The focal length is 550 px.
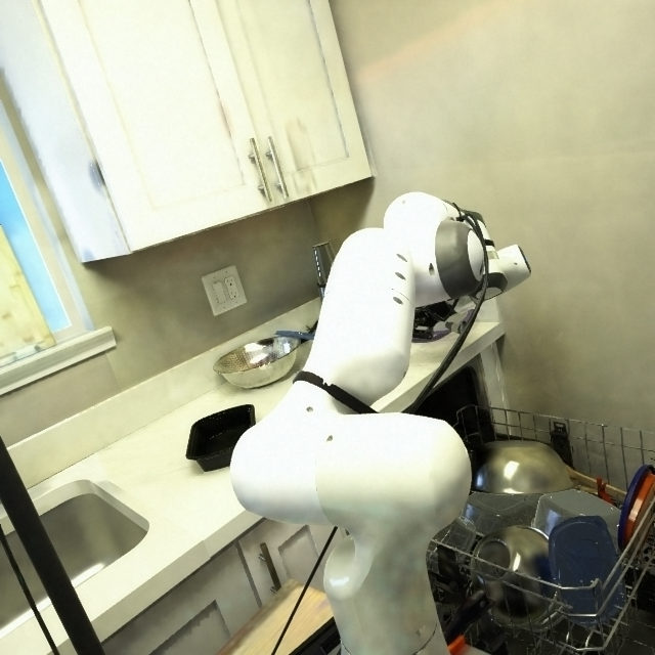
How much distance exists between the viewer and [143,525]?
3.482 feet

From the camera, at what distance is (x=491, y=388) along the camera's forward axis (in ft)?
5.121

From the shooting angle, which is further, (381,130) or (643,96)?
(381,130)

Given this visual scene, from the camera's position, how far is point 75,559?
130.0cm

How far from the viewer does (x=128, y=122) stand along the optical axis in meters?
1.137

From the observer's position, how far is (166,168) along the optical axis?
46.97 inches

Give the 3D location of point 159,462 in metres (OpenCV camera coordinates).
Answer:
(-0.387, 0.309, 1.253)

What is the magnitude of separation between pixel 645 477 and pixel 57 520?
1303 millimetres

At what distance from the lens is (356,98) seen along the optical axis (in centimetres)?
157.9

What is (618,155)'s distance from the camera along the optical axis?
115.1 centimetres

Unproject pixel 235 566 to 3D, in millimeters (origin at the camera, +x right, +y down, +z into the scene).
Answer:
(-165, 431, 984)

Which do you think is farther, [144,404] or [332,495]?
[144,404]

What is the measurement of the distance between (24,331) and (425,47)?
1.214m

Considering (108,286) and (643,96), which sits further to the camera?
(108,286)

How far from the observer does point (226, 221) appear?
128.5 cm

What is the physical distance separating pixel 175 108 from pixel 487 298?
792 mm

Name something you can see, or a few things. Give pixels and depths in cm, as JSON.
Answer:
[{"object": "cabinet door", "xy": [323, 129], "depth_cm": 149.6}, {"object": "silver bowl", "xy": [511, 462], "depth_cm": 125.0}, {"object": "silver colander", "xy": [241, 365], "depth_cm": 165.9}]

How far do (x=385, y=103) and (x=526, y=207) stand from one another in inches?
19.49
